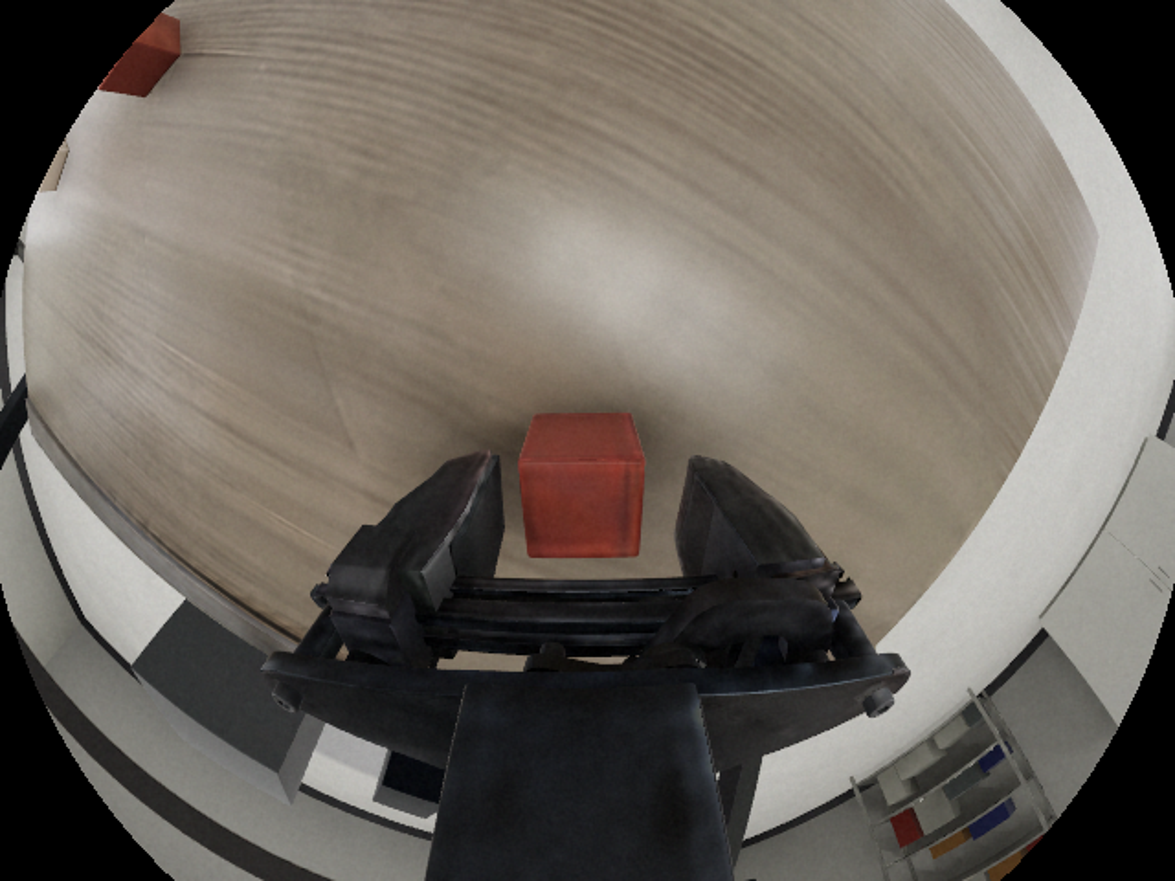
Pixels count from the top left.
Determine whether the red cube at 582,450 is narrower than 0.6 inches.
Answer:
No.
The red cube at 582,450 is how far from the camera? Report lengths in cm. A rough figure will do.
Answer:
Approx. 10 centimeters.
